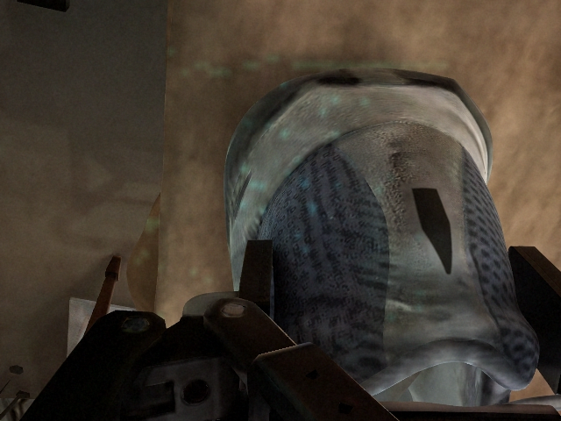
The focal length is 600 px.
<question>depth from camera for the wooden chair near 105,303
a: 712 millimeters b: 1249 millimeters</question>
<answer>b: 1249 millimeters</answer>
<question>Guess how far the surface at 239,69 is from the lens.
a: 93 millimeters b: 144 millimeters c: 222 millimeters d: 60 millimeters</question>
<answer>c: 222 millimeters</answer>
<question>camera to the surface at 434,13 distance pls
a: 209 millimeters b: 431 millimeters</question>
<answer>a: 209 millimeters</answer>
